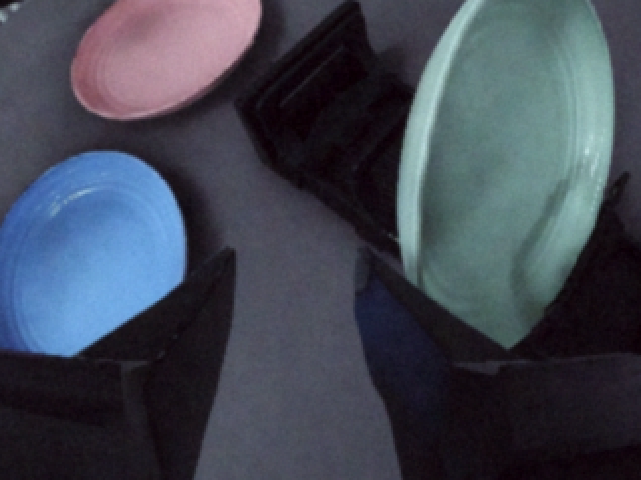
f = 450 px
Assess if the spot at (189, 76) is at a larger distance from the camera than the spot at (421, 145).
Yes.
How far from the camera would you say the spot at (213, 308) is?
Roughly 3.7 in.
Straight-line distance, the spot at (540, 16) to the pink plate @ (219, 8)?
Roughly 12.6 in.
